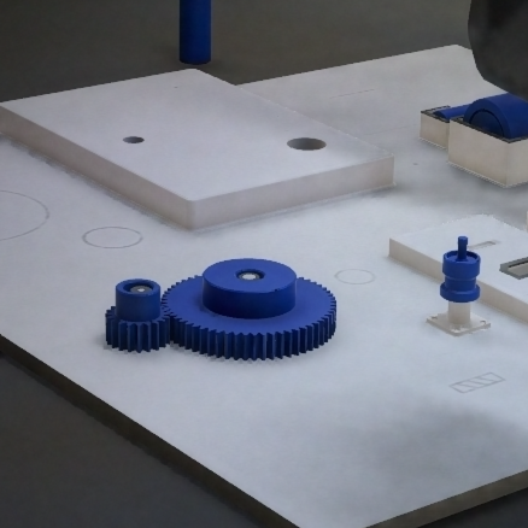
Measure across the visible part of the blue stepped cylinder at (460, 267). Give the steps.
True span ≈ 2.4 cm
Opposite edges: (460, 236), (460, 302)
Span in pixels = 302 - 236 = 66 px
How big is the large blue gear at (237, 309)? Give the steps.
True span ≈ 5.9 cm
Opposite edges: (170, 309), (336, 309)
Span in pixels = 336 - 170 = 166 px
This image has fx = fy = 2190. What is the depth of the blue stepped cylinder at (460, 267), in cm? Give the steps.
Distance = focal length * true span / span in pixels = 2190 * 2.4 / 66 = 79.6 cm
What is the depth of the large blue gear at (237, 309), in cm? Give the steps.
Distance = focal length * true span / span in pixels = 2190 * 5.9 / 166 = 77.8 cm
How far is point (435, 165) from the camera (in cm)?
96.0
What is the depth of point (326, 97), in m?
1.044
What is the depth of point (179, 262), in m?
0.838
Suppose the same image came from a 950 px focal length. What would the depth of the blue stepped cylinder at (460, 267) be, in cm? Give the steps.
Distance = focal length * true span / span in pixels = 950 * 2.4 / 66 = 34.5 cm
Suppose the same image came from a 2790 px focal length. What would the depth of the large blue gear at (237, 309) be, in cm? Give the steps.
Distance = focal length * true span / span in pixels = 2790 * 5.9 / 166 = 99.2 cm
